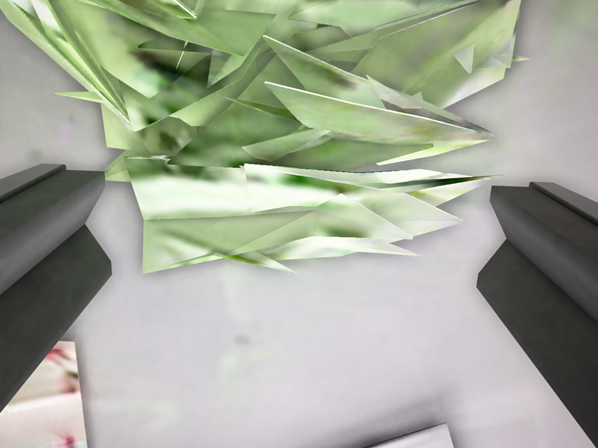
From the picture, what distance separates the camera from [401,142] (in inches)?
3.95

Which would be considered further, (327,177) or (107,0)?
(327,177)

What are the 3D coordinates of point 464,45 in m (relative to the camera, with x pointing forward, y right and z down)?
(0.093, 0.028, -0.030)

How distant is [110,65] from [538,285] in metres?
0.078

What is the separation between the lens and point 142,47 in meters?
0.088

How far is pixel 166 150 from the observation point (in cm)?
10.8

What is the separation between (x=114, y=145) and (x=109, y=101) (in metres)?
0.021

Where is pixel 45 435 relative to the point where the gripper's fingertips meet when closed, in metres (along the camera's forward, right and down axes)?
(0.022, -0.064, 0.056)

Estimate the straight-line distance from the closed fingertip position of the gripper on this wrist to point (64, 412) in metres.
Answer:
0.079

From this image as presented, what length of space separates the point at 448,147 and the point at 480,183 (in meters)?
0.010

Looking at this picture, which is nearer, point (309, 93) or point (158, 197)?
point (309, 93)

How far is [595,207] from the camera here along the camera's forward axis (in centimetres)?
8.7

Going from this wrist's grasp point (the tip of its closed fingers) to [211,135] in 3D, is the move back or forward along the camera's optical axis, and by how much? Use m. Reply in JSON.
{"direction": "back", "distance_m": 0.019}

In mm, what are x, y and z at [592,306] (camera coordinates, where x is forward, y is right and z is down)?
(73, 39, 11)

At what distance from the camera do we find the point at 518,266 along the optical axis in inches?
3.86

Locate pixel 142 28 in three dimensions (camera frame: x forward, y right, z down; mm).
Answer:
(86, -25, -31)

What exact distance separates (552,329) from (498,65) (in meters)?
0.049

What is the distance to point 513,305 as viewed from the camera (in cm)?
9.3

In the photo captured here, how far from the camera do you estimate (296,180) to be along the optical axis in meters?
0.098

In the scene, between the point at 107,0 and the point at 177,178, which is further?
the point at 177,178

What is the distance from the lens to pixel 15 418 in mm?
136

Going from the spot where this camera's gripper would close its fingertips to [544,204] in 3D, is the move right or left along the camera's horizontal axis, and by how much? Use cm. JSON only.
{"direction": "right", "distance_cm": 4.1}

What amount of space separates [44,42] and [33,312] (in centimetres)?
4.0

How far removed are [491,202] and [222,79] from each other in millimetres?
55

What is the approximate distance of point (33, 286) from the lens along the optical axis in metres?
0.082
